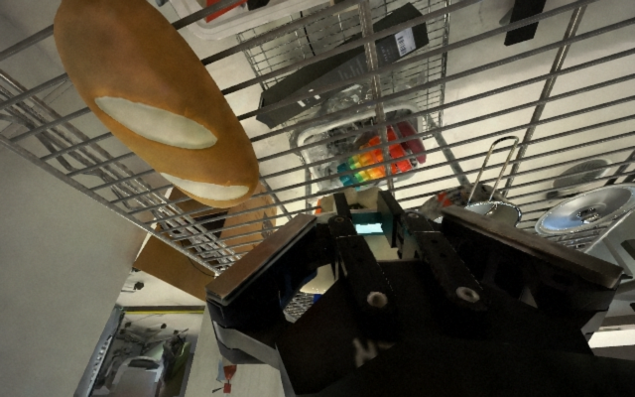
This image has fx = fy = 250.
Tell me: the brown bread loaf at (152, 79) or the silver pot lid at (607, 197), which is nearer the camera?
The brown bread loaf, it seems.
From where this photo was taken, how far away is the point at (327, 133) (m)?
0.752m, roughly.
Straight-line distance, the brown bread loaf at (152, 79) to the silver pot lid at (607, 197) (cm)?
It comes to 41.4cm.
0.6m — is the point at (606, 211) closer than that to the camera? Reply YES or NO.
YES.
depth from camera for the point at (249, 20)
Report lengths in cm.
I'd say 47.8cm.
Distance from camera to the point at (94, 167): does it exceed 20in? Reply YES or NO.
NO.
